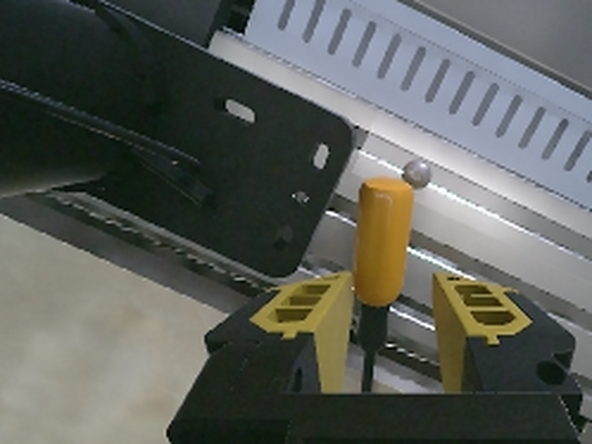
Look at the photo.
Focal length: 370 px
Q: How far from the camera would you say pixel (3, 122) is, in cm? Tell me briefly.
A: Pixel (3, 122) has a depth from the camera of 10.6 cm.
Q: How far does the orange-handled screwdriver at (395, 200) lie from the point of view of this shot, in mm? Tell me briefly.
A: The orange-handled screwdriver at (395, 200) appears at a camera distance of 131 mm.
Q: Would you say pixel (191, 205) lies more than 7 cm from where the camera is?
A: Yes.
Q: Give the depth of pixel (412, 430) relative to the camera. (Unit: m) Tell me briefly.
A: From the viewpoint of this photo, pixel (412, 430) is 0.061 m away.
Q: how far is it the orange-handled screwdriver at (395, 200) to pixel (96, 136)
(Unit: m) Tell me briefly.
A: Straight-line distance, the orange-handled screwdriver at (395, 200) to pixel (96, 136): 0.096 m.
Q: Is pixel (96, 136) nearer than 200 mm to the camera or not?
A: Yes.
